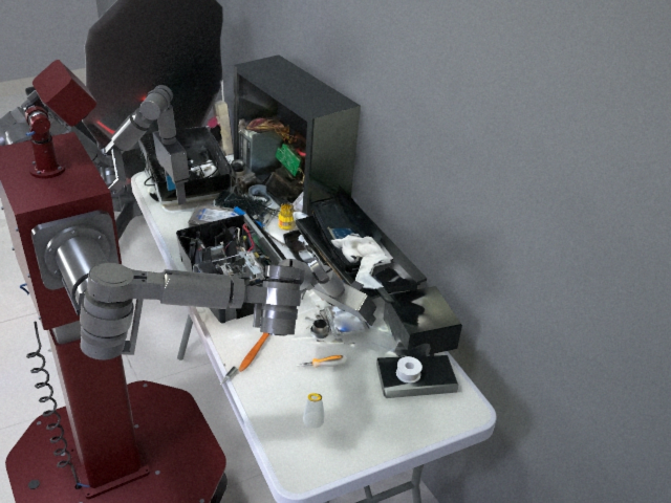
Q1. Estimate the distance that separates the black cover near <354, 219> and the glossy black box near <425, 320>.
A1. Approximately 0.41 m

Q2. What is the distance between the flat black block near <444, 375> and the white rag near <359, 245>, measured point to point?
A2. Approximately 0.42 m

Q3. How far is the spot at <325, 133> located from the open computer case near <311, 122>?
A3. Approximately 0.07 m

